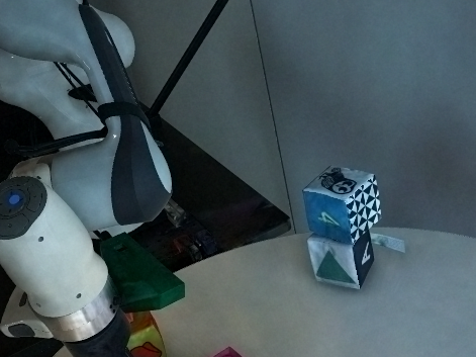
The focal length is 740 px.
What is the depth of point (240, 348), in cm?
104.9
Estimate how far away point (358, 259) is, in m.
1.089
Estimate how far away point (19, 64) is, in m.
1.203
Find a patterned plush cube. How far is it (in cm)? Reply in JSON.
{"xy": [335, 205], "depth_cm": 104.7}
